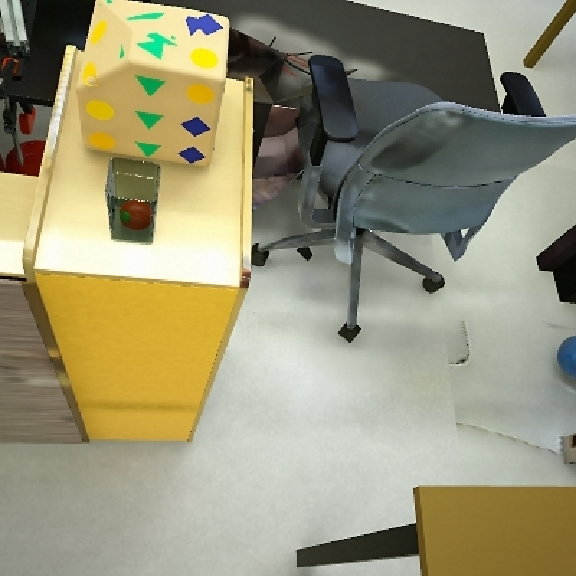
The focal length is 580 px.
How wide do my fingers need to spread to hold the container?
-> 2 inches
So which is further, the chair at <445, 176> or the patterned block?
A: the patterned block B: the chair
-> B
